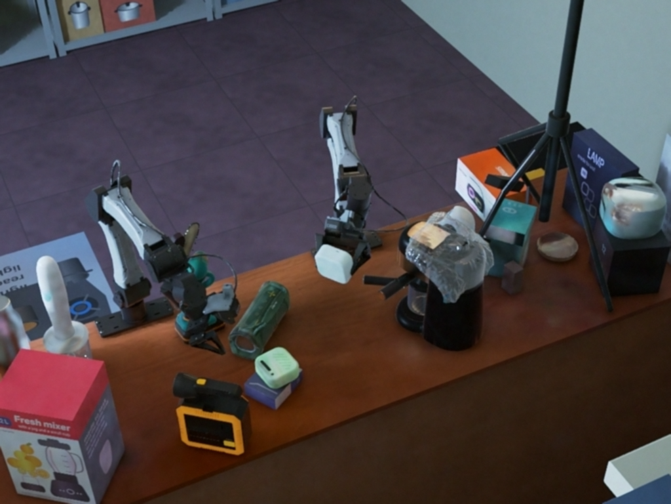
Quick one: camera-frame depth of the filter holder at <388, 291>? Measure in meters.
2.50 m

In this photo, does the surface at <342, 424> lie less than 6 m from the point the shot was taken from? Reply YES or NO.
YES

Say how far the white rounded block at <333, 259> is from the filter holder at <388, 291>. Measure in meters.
0.16 m

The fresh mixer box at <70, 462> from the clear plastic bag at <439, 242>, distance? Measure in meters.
0.97 m

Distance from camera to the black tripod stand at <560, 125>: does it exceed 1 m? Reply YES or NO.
YES

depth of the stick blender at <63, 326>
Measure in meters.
2.45 m

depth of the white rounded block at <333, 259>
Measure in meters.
2.46 m

